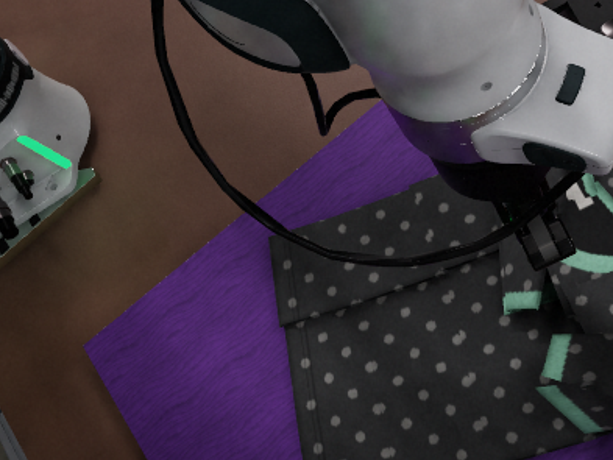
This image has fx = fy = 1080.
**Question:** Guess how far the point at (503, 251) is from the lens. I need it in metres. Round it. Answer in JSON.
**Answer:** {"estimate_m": 0.84}

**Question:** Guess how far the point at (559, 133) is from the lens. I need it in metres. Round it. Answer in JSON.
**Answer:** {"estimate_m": 0.51}

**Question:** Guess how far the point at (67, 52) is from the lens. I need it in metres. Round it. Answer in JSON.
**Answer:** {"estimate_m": 1.28}

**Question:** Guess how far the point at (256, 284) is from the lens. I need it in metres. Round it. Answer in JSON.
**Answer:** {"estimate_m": 0.94}

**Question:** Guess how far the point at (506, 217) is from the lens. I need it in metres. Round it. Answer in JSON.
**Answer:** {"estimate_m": 0.65}

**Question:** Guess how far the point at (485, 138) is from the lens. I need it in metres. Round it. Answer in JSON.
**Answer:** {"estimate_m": 0.52}

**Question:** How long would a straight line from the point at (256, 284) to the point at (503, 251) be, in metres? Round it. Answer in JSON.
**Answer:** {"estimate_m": 0.22}

